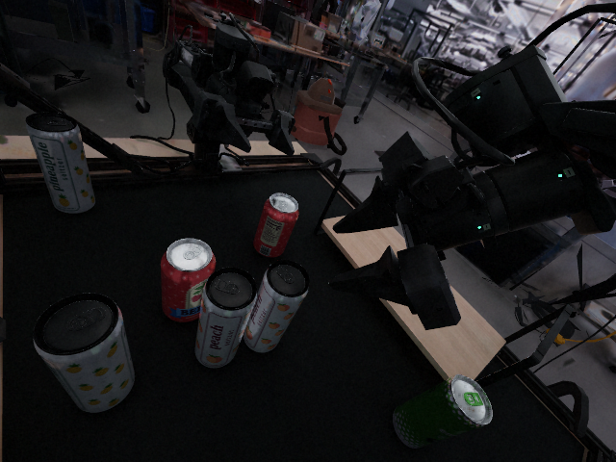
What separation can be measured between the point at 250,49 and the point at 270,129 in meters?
0.127

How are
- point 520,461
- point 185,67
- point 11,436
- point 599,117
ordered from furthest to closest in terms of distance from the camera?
point 185,67, point 520,461, point 11,436, point 599,117

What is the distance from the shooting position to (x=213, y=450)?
310mm

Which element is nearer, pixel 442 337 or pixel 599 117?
pixel 599 117

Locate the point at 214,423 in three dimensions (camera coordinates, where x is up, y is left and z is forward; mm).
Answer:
(-234, 114, 328)

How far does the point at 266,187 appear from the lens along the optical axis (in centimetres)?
71.7

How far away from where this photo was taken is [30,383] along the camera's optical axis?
0.300 meters

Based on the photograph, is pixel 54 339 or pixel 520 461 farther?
pixel 520 461

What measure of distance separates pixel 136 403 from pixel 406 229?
0.364 meters

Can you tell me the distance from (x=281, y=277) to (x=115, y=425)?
242 millimetres

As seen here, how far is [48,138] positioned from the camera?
0.373m

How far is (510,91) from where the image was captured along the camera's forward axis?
21.0 cm

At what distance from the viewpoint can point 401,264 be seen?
197 millimetres

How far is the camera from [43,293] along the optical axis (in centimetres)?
36.7

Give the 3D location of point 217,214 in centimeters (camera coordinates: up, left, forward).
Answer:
(3.6, 19.7, 58.5)

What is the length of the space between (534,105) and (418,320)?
0.393 metres

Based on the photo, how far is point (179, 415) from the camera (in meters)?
0.323
